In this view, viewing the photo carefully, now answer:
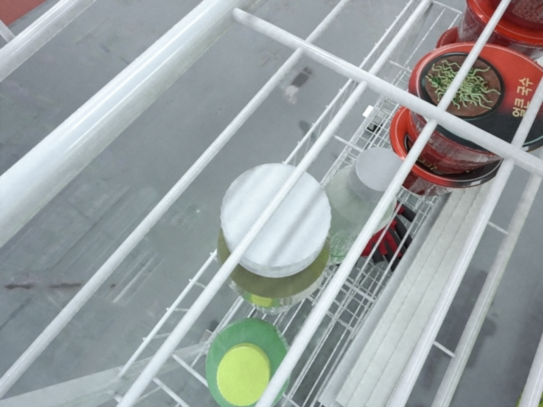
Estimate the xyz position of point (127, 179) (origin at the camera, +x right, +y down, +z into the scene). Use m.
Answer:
(-0.383, -0.064, 0.788)

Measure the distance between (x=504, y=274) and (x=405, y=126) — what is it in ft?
1.996

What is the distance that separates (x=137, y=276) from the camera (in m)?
0.696

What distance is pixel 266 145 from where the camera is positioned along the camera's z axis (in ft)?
2.725

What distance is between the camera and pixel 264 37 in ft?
3.223

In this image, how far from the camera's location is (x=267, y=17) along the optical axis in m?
1.017

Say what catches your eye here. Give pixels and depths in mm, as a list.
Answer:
- snack rack (107, 119): 87 mm

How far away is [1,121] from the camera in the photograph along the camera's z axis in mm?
854

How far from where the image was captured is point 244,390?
0.169 meters

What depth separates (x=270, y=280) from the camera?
116mm

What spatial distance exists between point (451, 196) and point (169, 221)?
615 mm

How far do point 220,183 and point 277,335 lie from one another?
23.95 inches

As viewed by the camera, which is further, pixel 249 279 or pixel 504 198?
pixel 504 198

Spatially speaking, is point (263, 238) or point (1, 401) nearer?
point (263, 238)

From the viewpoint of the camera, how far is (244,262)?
99 millimetres

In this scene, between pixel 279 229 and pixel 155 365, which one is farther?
pixel 279 229

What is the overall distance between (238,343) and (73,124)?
0.546 feet

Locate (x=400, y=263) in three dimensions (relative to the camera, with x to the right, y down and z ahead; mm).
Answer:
(144, 67, 332)
